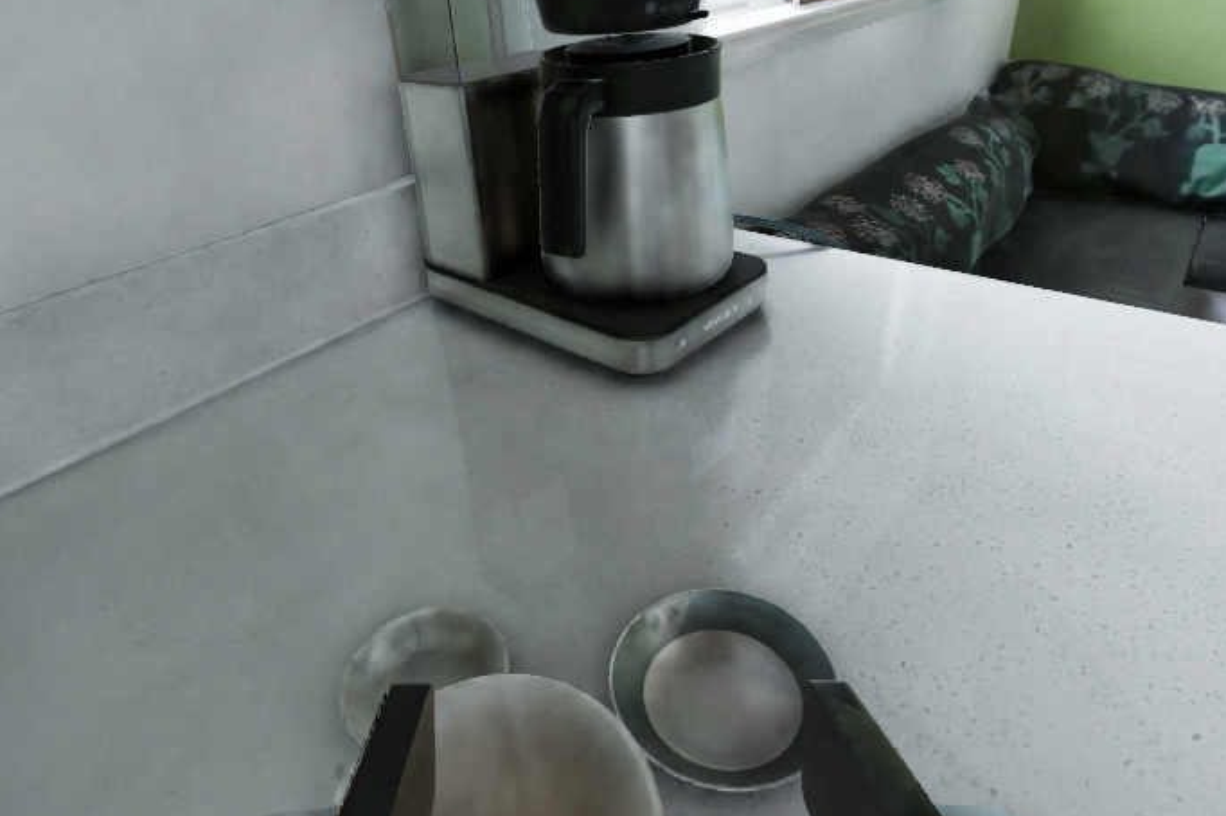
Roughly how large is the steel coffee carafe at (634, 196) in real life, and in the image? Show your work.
Actual span ≈ 16.5 cm
Opposite edges: (626, 63), (641, 303)
Apparent span = √((641 - 626)² + (303 - 63)²) = 240 px
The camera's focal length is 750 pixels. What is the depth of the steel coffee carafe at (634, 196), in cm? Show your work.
Depth = focal length × actual span / apparent span = 750 × 16.5 / 240 = 51.6 cm
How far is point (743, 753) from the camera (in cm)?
28.4
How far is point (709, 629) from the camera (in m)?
0.33
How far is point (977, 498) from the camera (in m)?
0.40
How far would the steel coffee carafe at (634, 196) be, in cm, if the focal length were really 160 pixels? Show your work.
Depth = focal length × actual span / apparent span = 160 × 16.5 / 240 = 11.0 cm
